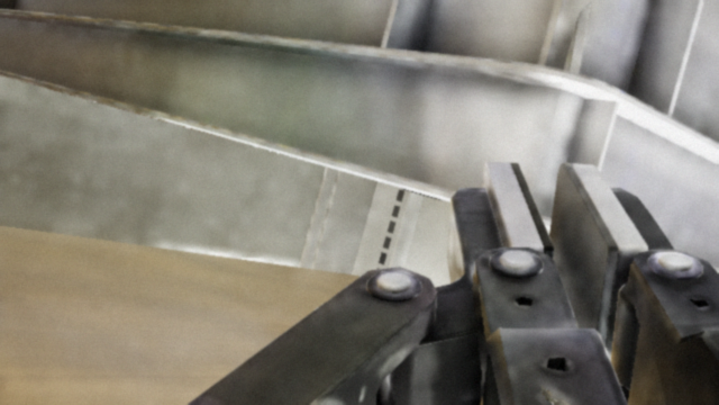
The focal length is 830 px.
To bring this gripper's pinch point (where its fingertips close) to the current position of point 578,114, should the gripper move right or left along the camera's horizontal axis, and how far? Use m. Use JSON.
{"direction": "right", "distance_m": 0.032}

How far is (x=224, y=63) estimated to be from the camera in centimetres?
38.6

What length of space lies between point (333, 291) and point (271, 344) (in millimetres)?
960

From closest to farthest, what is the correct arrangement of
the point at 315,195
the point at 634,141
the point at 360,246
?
the point at 634,141 < the point at 315,195 < the point at 360,246

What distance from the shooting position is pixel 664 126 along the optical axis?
267 millimetres

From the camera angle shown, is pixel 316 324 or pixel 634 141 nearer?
pixel 316 324

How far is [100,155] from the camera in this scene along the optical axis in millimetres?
973

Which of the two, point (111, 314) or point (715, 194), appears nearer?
point (715, 194)

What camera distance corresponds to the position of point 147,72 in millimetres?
438

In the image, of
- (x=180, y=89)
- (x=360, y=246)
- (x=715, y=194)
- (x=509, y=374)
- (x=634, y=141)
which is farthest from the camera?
(x=360, y=246)

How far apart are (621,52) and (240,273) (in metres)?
0.777

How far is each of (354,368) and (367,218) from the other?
1.208 meters

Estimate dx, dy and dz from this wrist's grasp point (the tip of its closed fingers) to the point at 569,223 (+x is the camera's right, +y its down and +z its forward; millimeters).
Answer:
(4, 3, -13)

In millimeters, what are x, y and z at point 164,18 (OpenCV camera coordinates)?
(-104, -98, 445)

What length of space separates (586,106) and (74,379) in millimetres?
339

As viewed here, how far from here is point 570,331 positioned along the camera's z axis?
0.320 ft

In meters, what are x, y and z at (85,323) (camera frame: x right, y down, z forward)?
(-0.195, 0.086, 0.591)

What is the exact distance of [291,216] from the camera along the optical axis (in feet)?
3.954

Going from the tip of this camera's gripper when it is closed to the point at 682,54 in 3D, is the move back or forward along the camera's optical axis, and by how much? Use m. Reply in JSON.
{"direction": "forward", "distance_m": 0.099}

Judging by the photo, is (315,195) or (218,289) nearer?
(218,289)

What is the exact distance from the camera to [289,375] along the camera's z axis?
0.098 metres

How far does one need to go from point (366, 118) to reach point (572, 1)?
0.296 feet

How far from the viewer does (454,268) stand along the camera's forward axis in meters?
0.147

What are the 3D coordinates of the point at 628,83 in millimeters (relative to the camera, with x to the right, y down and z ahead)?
(90, -39, 276)

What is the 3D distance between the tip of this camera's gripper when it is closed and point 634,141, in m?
0.127

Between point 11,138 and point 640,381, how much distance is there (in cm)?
88.6

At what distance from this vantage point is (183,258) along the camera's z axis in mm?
1000
